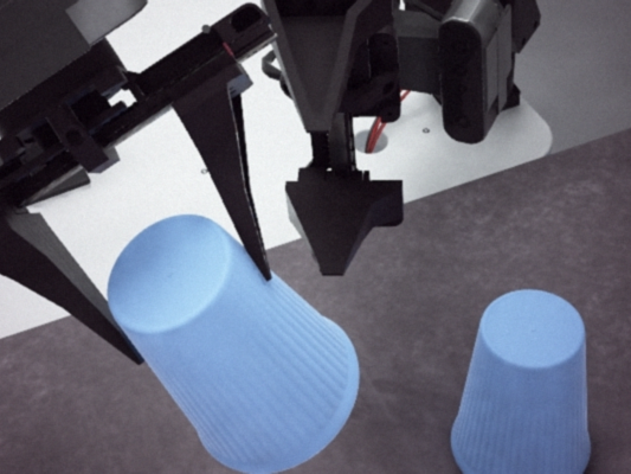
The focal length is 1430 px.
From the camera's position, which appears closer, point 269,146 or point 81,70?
point 81,70

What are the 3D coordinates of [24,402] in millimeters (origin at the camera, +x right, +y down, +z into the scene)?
(-176, 100, 860)

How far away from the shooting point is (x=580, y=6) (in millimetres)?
2312

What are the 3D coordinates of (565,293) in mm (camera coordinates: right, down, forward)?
(158, 36, 903)

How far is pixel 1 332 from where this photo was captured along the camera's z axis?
0.909 m

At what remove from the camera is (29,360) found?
0.883 m

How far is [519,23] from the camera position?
3.126ft

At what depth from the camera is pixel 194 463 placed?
825 millimetres

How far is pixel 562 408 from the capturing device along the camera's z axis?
29.77 inches

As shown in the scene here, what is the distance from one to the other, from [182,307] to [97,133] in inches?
3.13

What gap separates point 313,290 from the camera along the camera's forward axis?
0.913 meters

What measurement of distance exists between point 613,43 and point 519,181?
134.0 centimetres

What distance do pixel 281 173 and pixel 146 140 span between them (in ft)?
0.347

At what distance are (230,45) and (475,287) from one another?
0.391m

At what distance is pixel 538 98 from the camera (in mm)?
2162

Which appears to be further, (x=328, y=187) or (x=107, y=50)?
(x=328, y=187)

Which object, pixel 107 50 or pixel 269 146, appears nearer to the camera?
pixel 107 50
